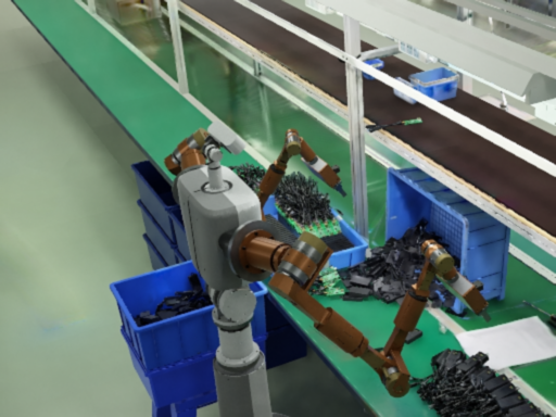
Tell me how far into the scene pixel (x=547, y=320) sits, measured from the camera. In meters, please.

3.0 m or so.

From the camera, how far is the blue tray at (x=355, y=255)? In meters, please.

The depth is 3.4 m.

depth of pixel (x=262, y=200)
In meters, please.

Depth: 3.3 m.

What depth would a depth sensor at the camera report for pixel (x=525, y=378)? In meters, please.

The camera is 2.8 m from pixel (x=525, y=378).

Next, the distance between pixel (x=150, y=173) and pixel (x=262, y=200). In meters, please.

Best guess: 1.6 m.

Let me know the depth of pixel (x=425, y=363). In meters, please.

2.9 m or so.

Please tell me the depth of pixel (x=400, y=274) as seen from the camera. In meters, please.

That's 3.3 m.

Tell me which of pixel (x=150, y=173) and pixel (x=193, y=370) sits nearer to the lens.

Looks like pixel (x=193, y=370).

